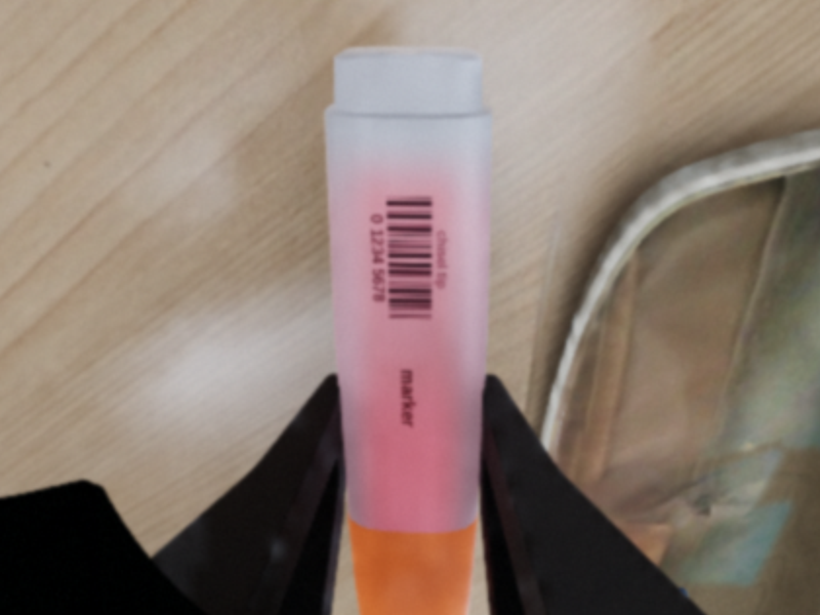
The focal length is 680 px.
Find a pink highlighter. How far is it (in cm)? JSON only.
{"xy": [422, 237], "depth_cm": 10.2}
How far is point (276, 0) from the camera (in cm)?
15.8
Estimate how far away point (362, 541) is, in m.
0.127
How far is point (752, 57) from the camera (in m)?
0.179
